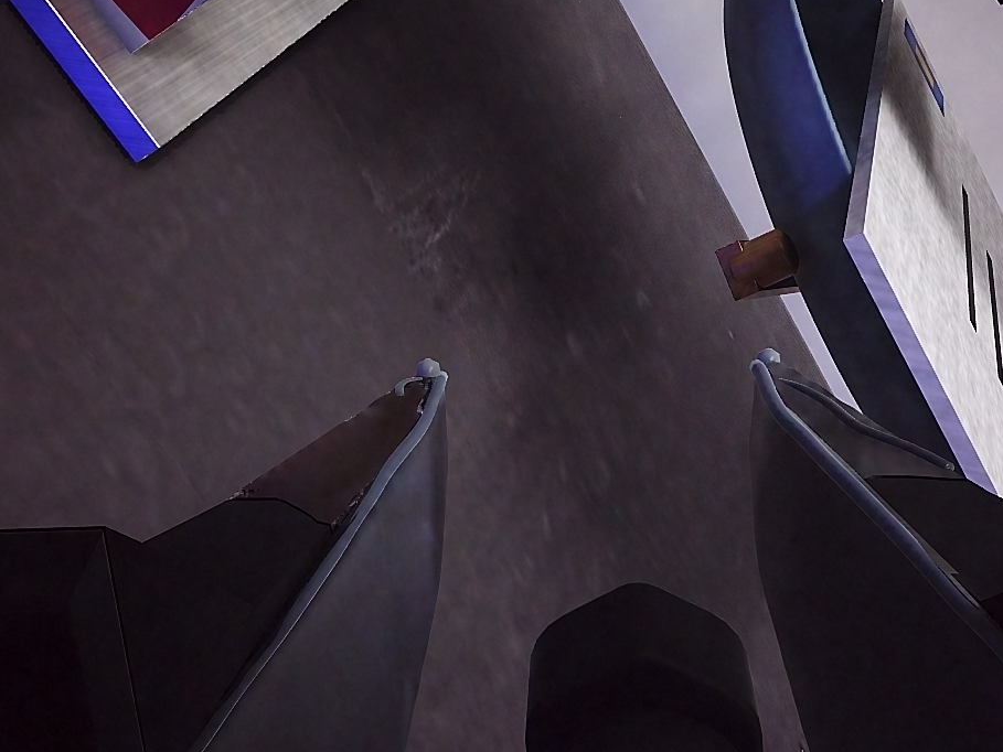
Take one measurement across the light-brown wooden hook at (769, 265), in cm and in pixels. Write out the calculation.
Real size ≈ 1.6 cm
Endpoints: (726, 279), (798, 256)
Apparent size = √((798 - 726)² + (279 - 256)²) = 76 px
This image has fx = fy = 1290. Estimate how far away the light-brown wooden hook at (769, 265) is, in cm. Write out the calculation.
Distance from the camera = focal length × real size / apparent size = 1290 × 1.6 / 76 = 27.2 cm
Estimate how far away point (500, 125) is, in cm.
48.1
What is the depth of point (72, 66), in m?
0.28
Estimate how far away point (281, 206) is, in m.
0.34
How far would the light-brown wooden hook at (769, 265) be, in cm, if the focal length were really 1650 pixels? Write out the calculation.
Distance from the camera = focal length × real size / apparent size = 1650 × 1.6 / 76 = 34.7 cm
